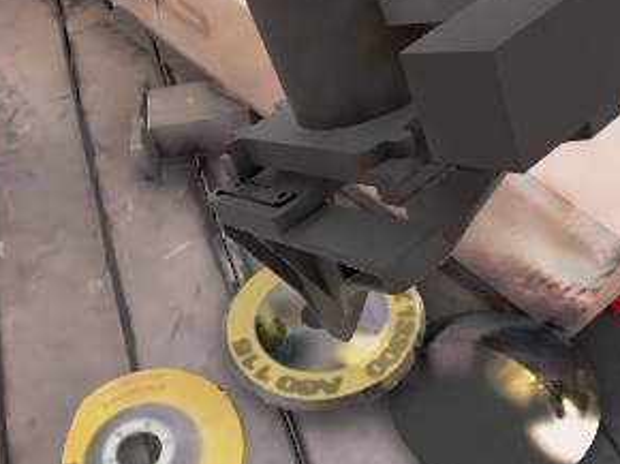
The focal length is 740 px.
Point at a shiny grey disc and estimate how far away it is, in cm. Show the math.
Location: (537, 418)
Opposite edges: (417, 356), (583, 453)
Apparent size = √((583 - 417)² + (453 - 356)²) = 192 px
True size ≈ 9.2 cm
Depth = focal length · true size / apparent size = 740 · 9.2 / 192 = 35.5 cm
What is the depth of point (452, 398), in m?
0.370
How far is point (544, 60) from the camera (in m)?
0.138
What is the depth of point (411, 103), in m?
0.214
